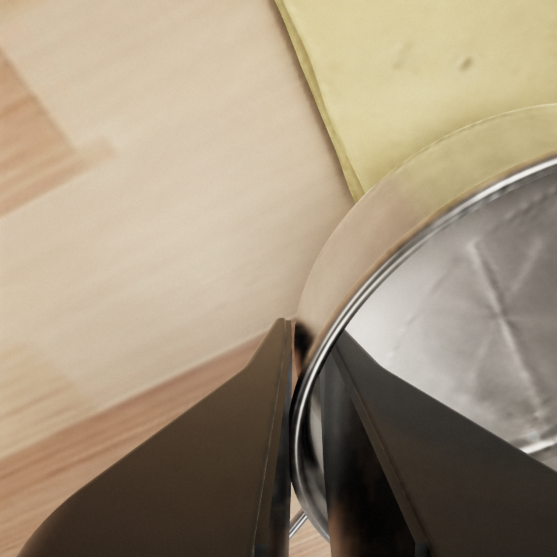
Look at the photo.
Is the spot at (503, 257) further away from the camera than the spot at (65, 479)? no
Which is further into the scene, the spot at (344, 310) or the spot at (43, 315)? the spot at (43, 315)
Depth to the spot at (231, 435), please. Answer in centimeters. about 7.0 centimeters
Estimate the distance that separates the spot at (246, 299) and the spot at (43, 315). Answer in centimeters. about 5.0 centimeters
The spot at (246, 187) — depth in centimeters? about 14.0 centimeters
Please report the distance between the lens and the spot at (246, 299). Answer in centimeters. about 15.7 centimeters
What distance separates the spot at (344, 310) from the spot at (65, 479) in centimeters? about 13.4 centimeters
